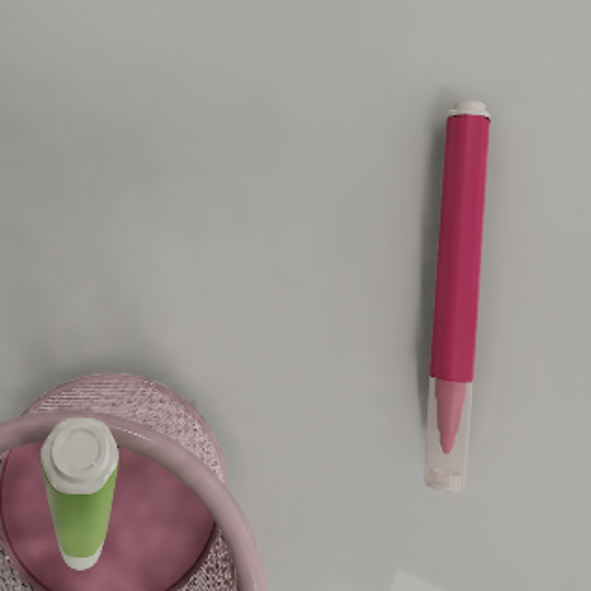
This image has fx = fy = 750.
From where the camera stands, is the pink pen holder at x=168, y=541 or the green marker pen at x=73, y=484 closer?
green marker pen

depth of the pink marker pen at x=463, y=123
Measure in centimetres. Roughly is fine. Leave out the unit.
26

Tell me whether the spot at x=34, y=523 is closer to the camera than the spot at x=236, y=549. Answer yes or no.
No.

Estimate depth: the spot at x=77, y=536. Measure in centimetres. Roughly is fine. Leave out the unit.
18

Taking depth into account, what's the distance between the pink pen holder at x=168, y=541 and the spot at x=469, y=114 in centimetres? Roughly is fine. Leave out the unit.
18

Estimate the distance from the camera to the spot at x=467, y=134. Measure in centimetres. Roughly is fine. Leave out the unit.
26

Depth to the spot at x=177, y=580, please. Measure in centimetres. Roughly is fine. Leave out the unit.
26

